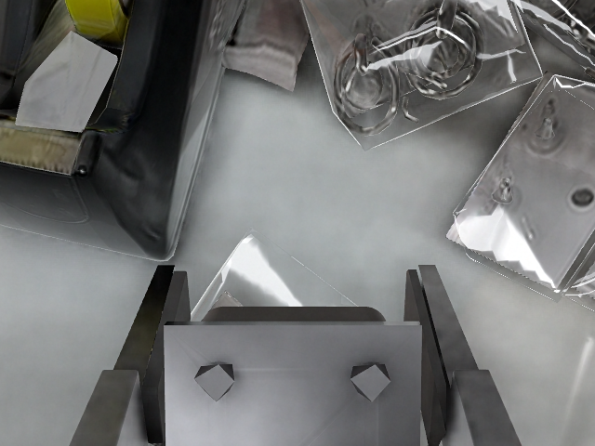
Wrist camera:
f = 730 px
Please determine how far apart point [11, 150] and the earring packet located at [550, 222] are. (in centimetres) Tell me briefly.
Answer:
It's about 14cm.
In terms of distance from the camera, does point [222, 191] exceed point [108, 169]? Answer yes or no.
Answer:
yes
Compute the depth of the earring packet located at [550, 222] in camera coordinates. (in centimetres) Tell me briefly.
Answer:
Roughly 20cm.
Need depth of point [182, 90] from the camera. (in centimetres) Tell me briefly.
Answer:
19cm.
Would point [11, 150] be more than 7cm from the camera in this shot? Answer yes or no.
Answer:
yes
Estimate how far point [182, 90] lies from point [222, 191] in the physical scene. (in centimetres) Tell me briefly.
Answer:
About 4cm.
